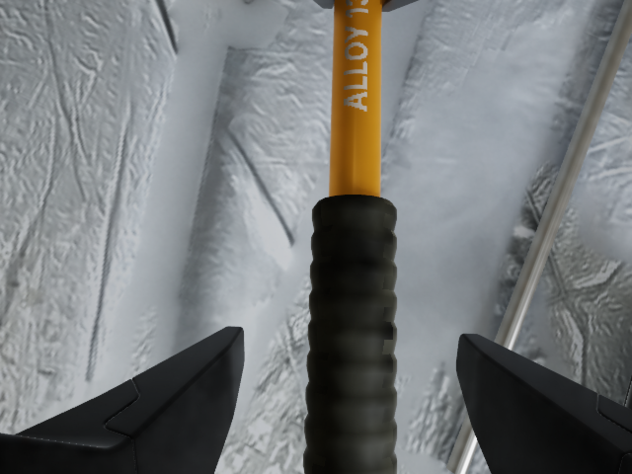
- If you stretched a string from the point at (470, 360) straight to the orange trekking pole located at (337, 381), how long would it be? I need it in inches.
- Around 1.4 inches
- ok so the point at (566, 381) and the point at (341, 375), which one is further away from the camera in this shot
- The point at (341, 375)
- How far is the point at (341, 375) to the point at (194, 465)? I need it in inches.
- Around 1.9 inches
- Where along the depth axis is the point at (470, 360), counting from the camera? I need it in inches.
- Around 3.8 inches
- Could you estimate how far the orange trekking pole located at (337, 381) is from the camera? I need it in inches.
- Around 4.6 inches
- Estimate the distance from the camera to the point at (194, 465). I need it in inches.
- Around 3.0 inches
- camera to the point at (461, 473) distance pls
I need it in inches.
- Around 9.7 inches
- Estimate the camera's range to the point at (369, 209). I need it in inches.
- Around 4.9 inches
